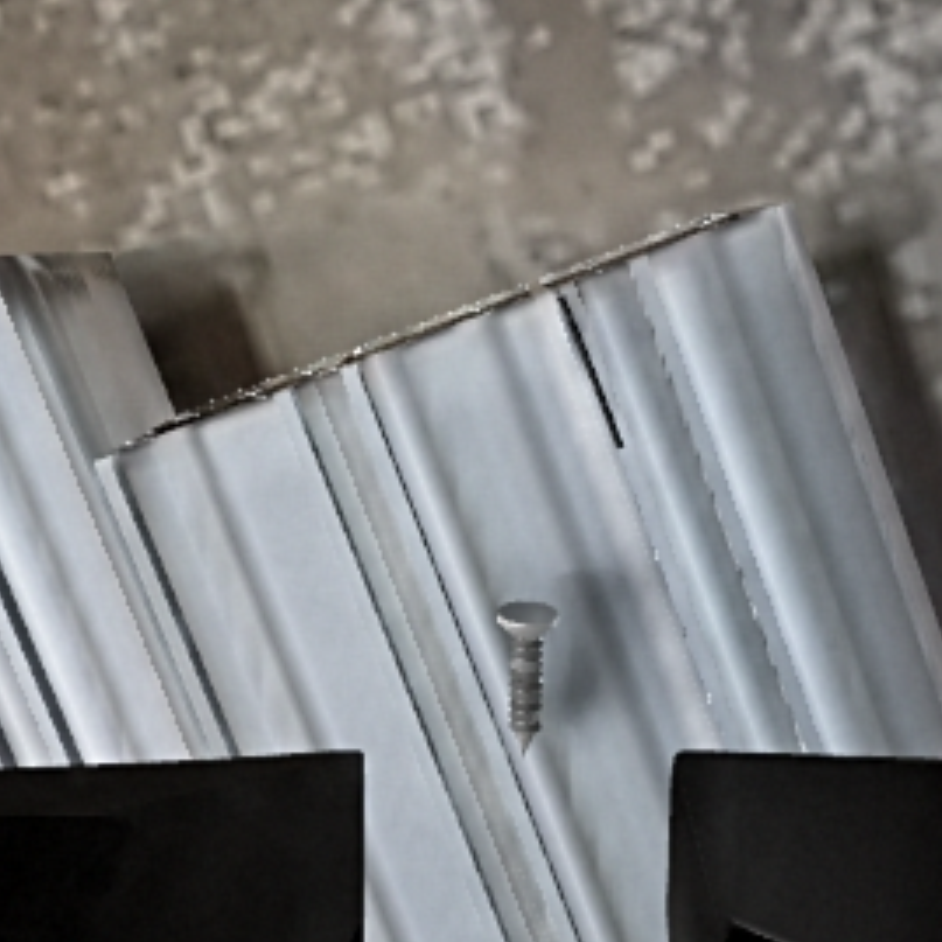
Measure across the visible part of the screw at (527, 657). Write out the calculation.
Real span ≈ 1.9 cm
Edge pixels: (527, 603), (527, 749)
Span in the image = 749 - 603 = 146 px
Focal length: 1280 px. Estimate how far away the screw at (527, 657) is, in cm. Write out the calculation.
Depth = focal length · real span / span in the image = 1280 · 1.9 / 146 = 16.7 cm
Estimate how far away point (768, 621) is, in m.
0.155
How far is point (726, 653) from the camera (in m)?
0.160
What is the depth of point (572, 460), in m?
0.159
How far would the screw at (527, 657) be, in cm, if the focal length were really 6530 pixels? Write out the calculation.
Depth = focal length · real span / span in the image = 6530 · 1.9 / 146 = 85.0 cm
